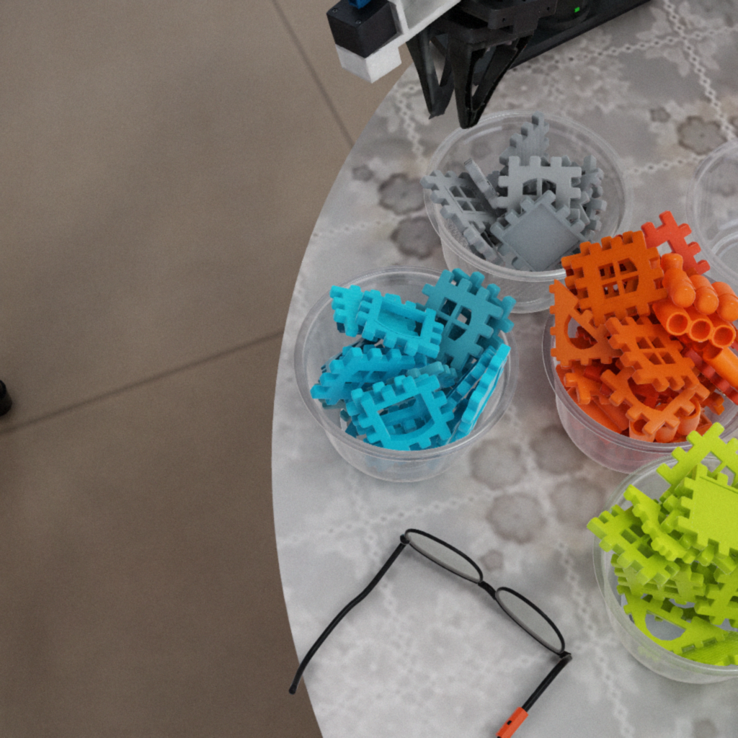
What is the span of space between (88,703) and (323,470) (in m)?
0.797

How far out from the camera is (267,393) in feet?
6.191

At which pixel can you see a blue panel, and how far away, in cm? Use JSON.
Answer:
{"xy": [478, 396], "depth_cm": 90.7}

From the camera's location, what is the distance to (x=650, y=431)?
3.013 ft

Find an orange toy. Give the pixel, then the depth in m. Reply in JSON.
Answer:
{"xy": [687, 290], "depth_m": 0.911}

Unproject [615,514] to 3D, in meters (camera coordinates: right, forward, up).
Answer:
(0.148, 0.901, -0.087)

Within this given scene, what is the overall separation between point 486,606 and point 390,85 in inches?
51.21

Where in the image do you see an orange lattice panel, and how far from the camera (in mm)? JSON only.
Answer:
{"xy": [651, 369], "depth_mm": 900}

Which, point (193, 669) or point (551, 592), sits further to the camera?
point (193, 669)

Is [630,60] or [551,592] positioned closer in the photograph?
[551,592]

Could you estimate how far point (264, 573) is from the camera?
5.806ft

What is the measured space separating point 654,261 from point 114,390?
106.0 centimetres

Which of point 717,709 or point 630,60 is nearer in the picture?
point 717,709

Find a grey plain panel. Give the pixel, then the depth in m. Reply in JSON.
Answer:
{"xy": [532, 244], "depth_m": 0.997}

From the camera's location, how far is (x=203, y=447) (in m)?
1.847

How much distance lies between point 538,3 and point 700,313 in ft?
0.735

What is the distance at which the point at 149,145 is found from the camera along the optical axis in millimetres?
2069

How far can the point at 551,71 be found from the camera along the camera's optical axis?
3.888ft

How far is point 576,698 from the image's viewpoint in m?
0.933

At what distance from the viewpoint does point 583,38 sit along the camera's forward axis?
1203 millimetres

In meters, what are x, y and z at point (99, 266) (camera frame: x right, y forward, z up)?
(-0.354, 1.970, 0.135)
